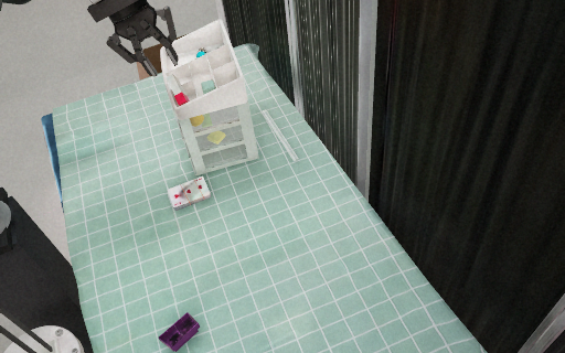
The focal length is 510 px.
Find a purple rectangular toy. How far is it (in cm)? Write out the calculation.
Position in the image: (168, 338)
Edge pixels: (172, 324), (187, 340)
Size in the image = √((187 - 172)² + (340 - 324)²) = 22 px
Physical size ≈ 3.9 cm
Distance = focal length · physical size / size in the image = 510 · 3.9 / 22 = 90.4 cm
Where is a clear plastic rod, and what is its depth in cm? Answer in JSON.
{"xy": [284, 140], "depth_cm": 119.3}
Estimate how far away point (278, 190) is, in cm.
111.3
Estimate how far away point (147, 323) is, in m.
0.943
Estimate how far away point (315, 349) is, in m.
0.888
